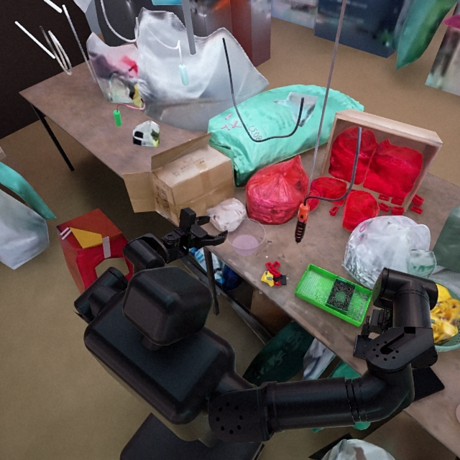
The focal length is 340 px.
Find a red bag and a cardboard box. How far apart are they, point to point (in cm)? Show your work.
Red bag: at (391, 178), depth ≈ 146.8 cm
Cardboard box: at (164, 187), depth ≈ 142.9 cm
Gap across the image ≈ 97.7 cm
Depth gap = 146.8 - 142.9 = 3.9 cm
Distance = √(gap across the image² + depth gap²) = √(97.7² + 3.9²) = 97.8 cm
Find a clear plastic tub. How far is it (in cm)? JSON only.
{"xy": [244, 239], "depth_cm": 147.9}
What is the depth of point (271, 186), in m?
1.48
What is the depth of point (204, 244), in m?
1.16
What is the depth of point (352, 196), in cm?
143.4
